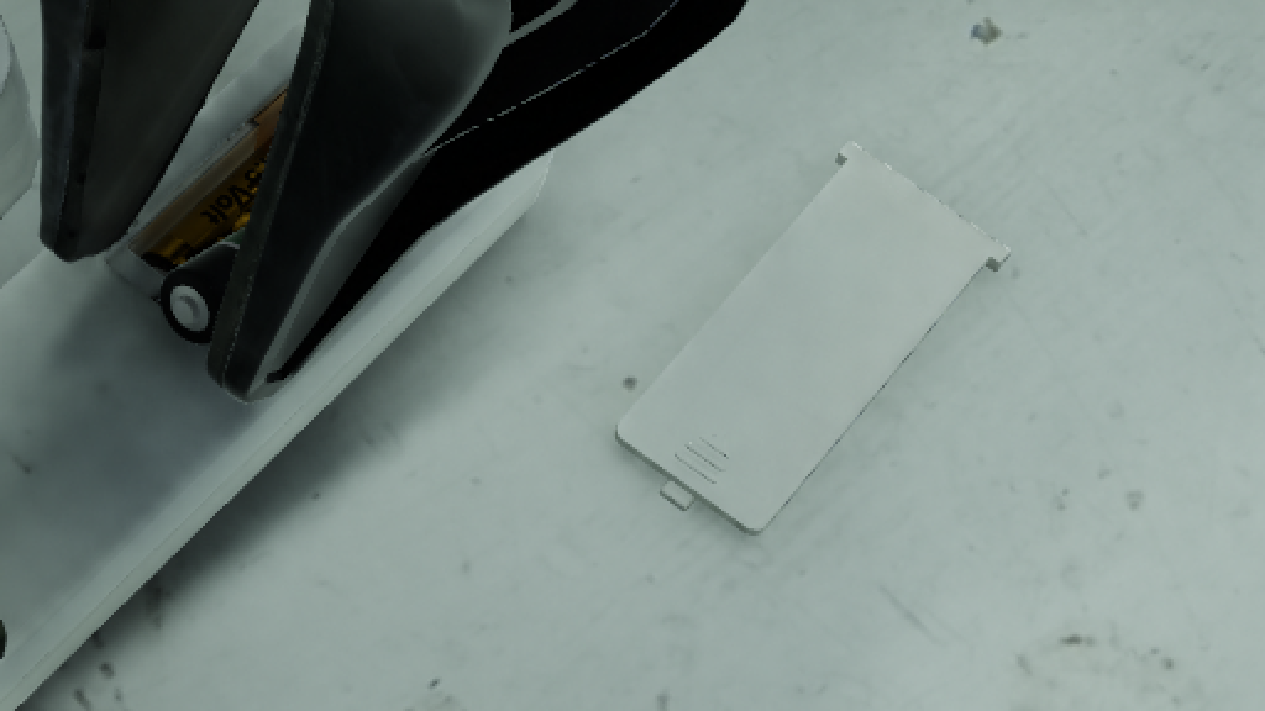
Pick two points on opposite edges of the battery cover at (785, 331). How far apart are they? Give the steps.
Real size ≈ 2.4 cm
Edges: (734, 290), (871, 402)
Size in pixels = √((871 − 734)² + (402 − 290)²) = 177 px
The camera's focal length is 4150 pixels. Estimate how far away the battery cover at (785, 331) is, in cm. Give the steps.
Distance = focal length × real size / size in pixels = 4150 × 2.4 / 177 = 56.3 cm
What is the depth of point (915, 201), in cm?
56.8
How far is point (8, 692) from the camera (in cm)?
49.4
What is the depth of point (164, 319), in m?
0.514
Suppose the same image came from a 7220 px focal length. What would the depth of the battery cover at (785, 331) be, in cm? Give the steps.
Distance = focal length × real size / size in pixels = 7220 × 2.4 / 177 = 97.9 cm
